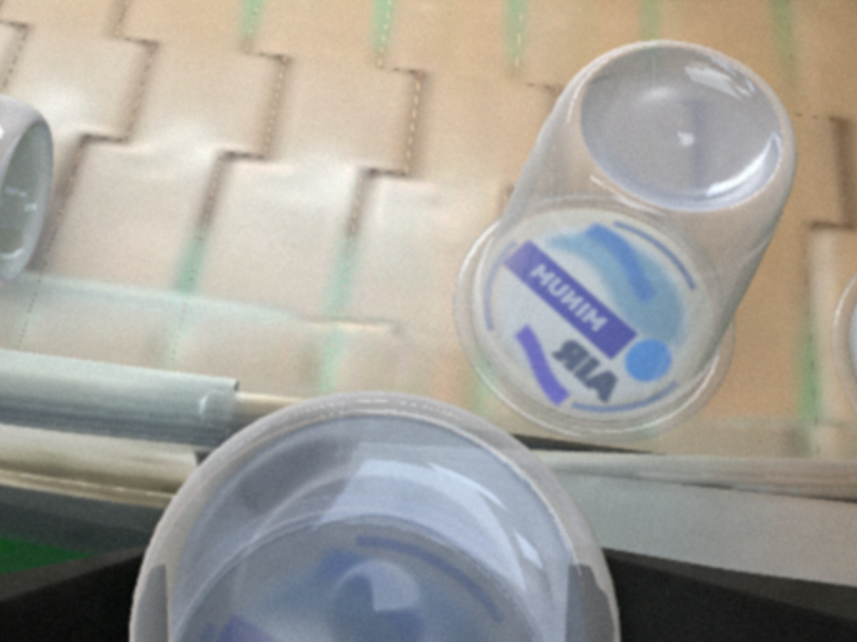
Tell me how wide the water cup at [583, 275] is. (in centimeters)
roughly 5.1 cm
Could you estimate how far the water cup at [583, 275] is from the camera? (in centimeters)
roughly 20.6 cm
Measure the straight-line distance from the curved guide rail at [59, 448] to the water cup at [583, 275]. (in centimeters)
roughly 11.5 cm
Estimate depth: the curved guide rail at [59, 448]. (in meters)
roughly 0.227 m
